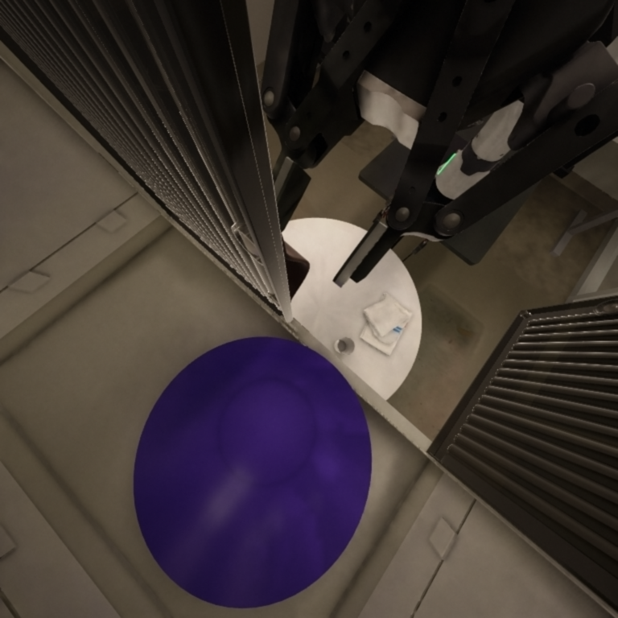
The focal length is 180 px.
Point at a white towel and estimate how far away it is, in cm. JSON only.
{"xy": [385, 310], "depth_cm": 77.8}
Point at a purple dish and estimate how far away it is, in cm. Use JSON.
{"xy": [249, 416], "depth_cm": 20.6}
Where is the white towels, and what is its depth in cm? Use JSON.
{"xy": [369, 334], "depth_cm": 76.4}
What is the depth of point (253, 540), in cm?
16.2
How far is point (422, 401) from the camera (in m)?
1.431
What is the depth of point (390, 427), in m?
0.215
